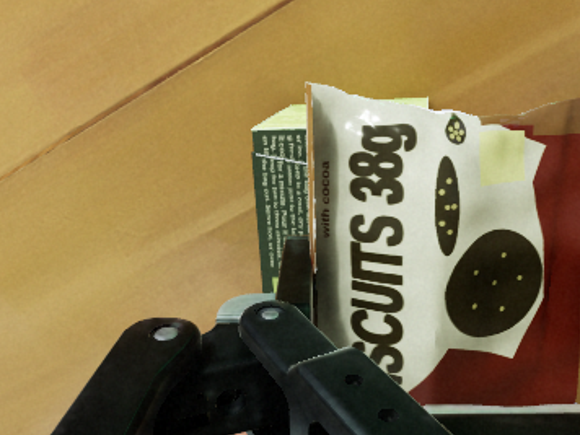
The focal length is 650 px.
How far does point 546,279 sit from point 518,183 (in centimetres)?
2.5

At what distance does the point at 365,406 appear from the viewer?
0.091 metres

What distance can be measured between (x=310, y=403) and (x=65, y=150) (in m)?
0.296

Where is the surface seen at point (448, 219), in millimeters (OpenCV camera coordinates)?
(35, 0, 138)

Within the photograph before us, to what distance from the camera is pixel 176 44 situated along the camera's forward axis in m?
0.329

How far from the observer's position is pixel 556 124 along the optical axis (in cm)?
14.5

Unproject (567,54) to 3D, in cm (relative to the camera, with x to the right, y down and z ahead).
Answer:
(12.8, -7.5, 28.7)

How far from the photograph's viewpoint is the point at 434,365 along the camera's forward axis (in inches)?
5.69

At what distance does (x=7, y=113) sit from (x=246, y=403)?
0.293 metres

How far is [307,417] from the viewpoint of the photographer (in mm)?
100

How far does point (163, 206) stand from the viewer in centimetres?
35.6

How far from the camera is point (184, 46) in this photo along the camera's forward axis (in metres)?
0.328

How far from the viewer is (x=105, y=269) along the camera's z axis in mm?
375

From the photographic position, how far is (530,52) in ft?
0.954

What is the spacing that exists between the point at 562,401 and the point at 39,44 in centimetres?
30.3

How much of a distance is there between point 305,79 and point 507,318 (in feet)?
0.647

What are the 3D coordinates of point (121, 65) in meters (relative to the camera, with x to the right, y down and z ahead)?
(-0.085, -0.078, 0.339)
